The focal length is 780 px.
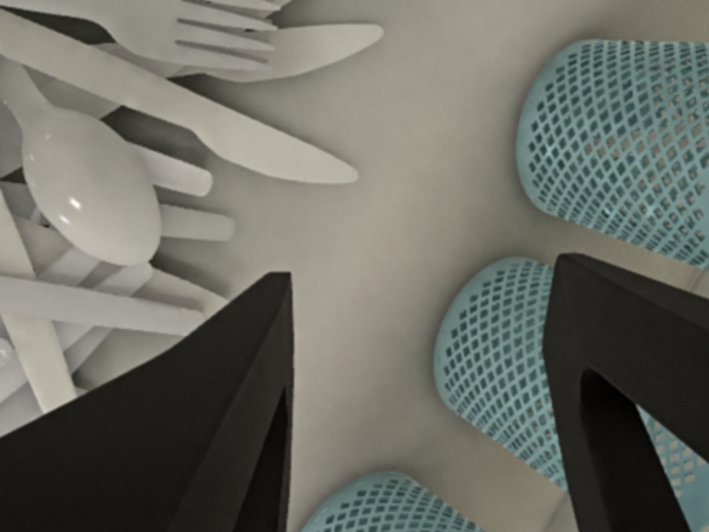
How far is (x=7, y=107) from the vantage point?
0.219m

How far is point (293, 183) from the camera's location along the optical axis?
0.290m

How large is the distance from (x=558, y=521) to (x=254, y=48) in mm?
336

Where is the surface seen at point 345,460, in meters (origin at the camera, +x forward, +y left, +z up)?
(0.348, 0.004, -0.086)

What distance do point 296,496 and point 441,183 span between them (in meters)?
0.148

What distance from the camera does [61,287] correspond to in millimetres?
227

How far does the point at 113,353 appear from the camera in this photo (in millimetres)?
268

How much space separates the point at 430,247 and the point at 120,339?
13.9cm

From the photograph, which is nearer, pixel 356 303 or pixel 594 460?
pixel 594 460

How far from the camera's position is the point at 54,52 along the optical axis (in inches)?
8.60

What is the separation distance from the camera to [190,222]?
0.873ft

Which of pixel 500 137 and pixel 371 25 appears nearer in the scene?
pixel 371 25

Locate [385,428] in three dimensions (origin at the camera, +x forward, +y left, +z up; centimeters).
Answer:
(35.7, -1.4, -7.4)

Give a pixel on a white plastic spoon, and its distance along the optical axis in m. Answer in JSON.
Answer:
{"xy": [117, 231], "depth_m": 0.233}

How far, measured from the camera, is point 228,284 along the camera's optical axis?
28.6 centimetres

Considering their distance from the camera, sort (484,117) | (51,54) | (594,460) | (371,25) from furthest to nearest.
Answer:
1. (484,117)
2. (371,25)
3. (51,54)
4. (594,460)

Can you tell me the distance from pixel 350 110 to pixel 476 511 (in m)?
0.232

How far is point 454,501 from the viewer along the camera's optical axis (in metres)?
0.402
